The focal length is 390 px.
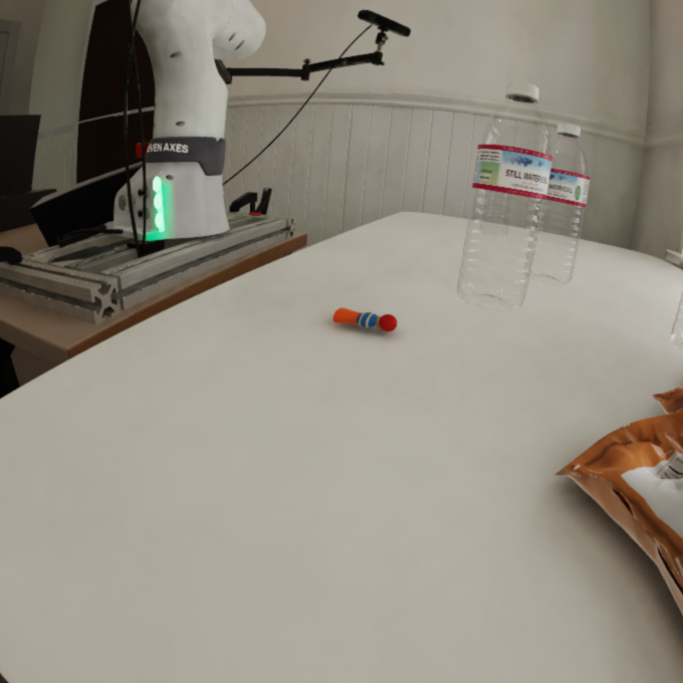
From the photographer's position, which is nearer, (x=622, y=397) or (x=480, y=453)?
(x=480, y=453)

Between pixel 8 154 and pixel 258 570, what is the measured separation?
126.9 centimetres

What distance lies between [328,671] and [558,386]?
0.19 m

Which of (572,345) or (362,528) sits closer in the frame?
(362,528)

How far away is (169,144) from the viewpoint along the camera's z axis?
0.45 meters

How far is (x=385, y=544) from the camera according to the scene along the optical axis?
109 mm

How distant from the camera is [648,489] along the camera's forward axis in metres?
0.10

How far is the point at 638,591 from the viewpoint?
0.08 metres

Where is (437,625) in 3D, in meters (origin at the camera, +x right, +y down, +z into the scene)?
(0.022, 0.076, 0.083)

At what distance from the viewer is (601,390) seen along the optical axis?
0.19 metres

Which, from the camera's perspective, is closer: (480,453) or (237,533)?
(237,533)

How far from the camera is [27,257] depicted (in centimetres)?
40.5

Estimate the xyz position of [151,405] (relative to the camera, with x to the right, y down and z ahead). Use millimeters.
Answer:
(-88, 30, 166)

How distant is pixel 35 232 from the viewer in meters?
0.74

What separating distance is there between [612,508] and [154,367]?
21.8cm

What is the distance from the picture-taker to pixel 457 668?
70 mm

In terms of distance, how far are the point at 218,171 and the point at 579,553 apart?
57.8cm
